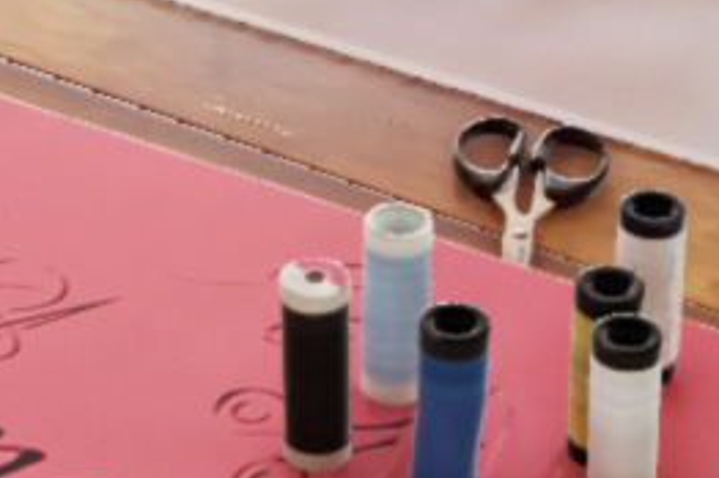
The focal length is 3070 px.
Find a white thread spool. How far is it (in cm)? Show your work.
Pixel: (632, 465)
Endpoints: (590, 416), (658, 418)
Apparent size = sqrt((658 - 590)^2 + (418 - 416)^2) = 68 px
Actual size ≈ 1.8 cm
Depth = focal length * actual size / apparent size = 3070 * 1.8 / 68 = 81.3 cm
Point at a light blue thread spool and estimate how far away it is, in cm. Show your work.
Pixel: (388, 353)
Endpoints: (394, 405), (398, 203)
Apparent size = sqrt((398 - 394)^2 + (405 - 203)^2) = 202 px
Actual size ≈ 5.8 cm
Depth = focal length * actual size / apparent size = 3070 * 5.8 / 202 = 88.1 cm
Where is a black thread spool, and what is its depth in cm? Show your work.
Pixel: (311, 322)
Endpoints: (282, 365), (351, 365)
Apparent size = 351 - 282 = 69 px
Actual size ≈ 1.8 cm
Depth = focal length * actual size / apparent size = 3070 * 1.8 / 69 = 80.1 cm
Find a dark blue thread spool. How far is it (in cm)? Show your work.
Pixel: (459, 350)
Endpoints: (417, 408), (485, 412)
Apparent size = sqrt((485 - 417)^2 + (412 - 408)^2) = 68 px
Actual size ≈ 1.8 cm
Depth = focal length * actual size / apparent size = 3070 * 1.8 / 68 = 81.3 cm
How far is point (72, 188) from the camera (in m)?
0.932
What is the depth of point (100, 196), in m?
0.929
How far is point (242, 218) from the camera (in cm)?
92.5
